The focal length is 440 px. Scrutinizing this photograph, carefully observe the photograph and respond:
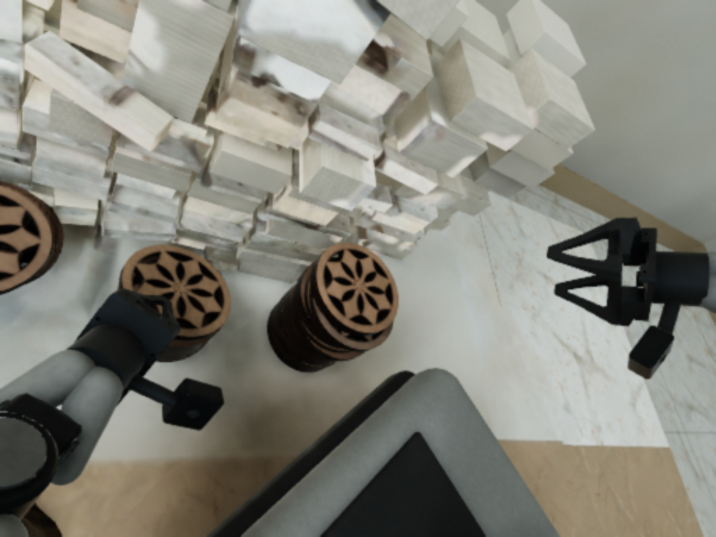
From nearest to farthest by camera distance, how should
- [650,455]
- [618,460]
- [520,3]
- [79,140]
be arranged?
[79,140] < [520,3] < [618,460] < [650,455]

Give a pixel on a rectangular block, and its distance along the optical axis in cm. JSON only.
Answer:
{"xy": [308, 87], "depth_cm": 41.7}

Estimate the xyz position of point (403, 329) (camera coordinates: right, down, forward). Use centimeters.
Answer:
(9.0, 12.1, 86.8)

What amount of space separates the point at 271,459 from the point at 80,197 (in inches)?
16.99

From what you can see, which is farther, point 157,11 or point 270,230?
point 270,230

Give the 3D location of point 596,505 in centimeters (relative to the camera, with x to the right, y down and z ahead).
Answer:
(52.6, 52.3, 96.3)

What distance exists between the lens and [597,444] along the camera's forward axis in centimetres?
106.5

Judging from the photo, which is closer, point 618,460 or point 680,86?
point 618,460

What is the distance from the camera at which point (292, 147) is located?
21.15 inches

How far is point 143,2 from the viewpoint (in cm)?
36.8

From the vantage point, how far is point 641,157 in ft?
4.81

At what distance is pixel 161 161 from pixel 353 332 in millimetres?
314

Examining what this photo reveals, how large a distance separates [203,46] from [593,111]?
1.22 metres

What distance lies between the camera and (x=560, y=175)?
1.50 metres

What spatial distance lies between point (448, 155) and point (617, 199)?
1.43 m

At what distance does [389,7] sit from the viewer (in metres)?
0.34

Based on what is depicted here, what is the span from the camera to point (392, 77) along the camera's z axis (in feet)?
1.48

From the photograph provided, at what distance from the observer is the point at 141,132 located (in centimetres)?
42.6
